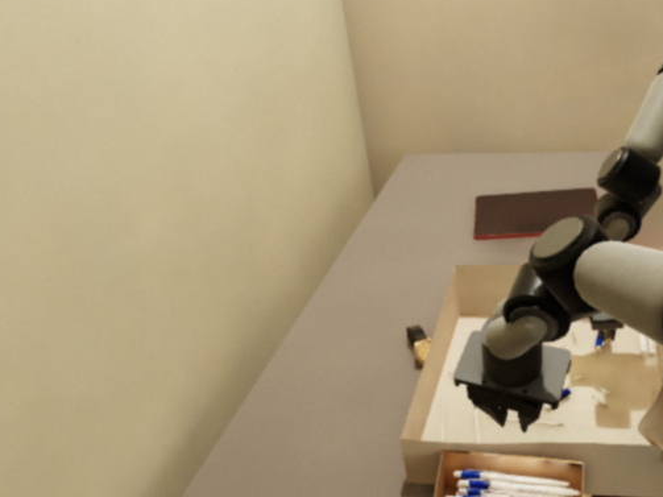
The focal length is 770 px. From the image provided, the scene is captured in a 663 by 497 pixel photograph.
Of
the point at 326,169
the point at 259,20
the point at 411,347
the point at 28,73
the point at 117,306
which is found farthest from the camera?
the point at 326,169

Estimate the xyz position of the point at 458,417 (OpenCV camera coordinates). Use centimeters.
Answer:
(18.2, 24.2, 110.5)

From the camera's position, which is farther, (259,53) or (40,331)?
(259,53)

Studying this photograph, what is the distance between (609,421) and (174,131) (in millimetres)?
760

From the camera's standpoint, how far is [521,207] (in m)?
1.591

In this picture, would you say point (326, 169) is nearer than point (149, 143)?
No

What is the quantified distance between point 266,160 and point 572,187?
2.161ft

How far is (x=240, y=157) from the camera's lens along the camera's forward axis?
1.395 meters

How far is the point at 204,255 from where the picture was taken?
4.208 ft

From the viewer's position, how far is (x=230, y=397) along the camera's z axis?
1.370 meters

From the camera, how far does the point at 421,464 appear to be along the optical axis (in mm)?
996

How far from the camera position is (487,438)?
41.69 inches

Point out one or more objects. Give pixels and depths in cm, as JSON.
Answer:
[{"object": "finished pen", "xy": [490, 476], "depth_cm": 94.9}]

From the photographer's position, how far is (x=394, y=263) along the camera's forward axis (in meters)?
1.507

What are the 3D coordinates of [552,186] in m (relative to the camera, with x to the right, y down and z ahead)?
(0.479, -0.134, 1.667)

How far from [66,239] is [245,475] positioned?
15.99 inches

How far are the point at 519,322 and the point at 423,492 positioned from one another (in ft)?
1.412

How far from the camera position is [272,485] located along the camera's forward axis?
1057 millimetres
